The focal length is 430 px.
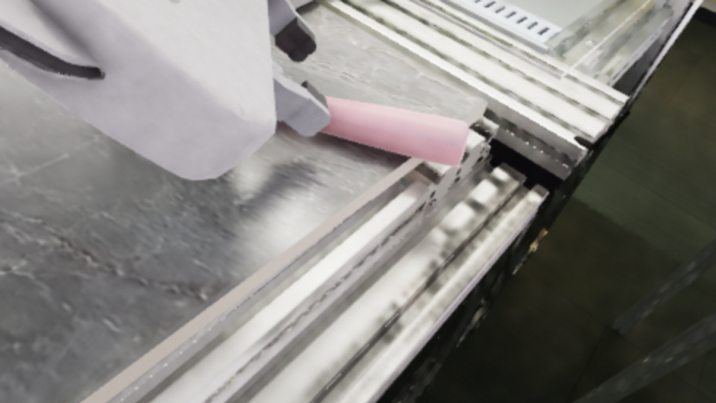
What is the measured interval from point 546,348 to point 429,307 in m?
0.90

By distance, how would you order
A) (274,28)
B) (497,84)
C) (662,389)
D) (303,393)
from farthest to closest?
1. (662,389)
2. (497,84)
3. (274,28)
4. (303,393)

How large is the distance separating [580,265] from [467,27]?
1012 millimetres

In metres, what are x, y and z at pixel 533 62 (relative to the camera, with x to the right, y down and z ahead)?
(0.131, -0.103, 0.317)

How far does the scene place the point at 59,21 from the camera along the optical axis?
0.378ft

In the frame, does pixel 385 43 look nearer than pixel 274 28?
No

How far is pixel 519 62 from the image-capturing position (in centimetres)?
33.3

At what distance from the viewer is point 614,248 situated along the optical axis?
3.913 ft

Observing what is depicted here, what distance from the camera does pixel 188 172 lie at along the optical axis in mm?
148

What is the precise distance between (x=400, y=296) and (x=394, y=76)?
0.498 ft

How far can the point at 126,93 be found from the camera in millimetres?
127

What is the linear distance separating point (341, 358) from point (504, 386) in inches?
33.15

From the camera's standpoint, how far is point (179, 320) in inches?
6.93

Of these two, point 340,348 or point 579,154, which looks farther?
point 579,154

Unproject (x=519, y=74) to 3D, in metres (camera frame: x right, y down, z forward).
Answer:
(0.126, -0.099, 0.332)

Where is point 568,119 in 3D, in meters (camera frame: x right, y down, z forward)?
(0.146, -0.057, 0.290)

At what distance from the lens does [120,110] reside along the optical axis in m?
0.13

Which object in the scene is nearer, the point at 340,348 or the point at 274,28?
the point at 340,348

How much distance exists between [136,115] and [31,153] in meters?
0.14

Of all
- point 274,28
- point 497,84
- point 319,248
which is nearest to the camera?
point 319,248

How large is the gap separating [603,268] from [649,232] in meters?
0.25

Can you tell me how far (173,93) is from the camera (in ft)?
0.42

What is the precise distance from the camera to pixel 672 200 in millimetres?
1347
